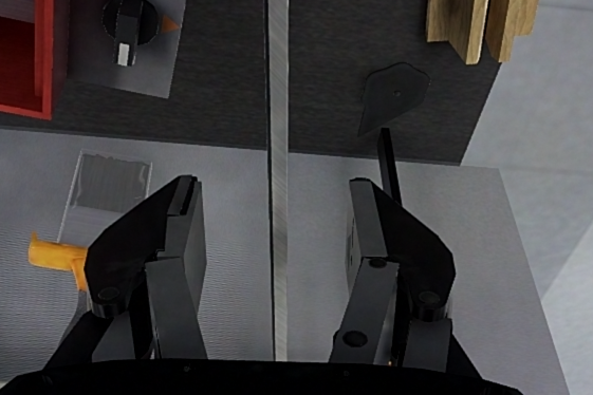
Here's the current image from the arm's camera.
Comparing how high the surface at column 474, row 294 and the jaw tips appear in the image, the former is lower.
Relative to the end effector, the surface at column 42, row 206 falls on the left.
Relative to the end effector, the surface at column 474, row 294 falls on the right.
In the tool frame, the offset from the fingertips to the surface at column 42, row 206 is 196 millimeters left, 181 millimeters down and 320 millimeters forward.
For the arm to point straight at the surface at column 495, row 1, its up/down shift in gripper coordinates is 19 millimeters down.
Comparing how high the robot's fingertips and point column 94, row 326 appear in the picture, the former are higher.
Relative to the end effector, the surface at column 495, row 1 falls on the right.
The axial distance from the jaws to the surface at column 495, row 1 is 336 millimeters.
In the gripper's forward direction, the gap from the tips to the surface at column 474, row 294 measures 277 millimeters.
